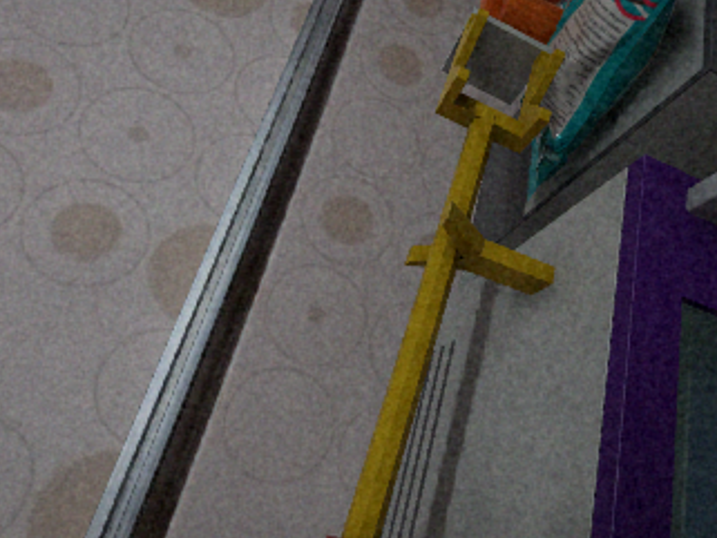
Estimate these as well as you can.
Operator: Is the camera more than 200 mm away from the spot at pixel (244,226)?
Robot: yes
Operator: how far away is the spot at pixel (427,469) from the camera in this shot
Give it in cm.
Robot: 25.1
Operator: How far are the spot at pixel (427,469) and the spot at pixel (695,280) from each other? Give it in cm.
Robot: 15.6
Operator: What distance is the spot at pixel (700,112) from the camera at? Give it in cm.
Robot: 22.8
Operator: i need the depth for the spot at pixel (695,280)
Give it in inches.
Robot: 6.1
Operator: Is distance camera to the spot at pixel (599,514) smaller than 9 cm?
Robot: no
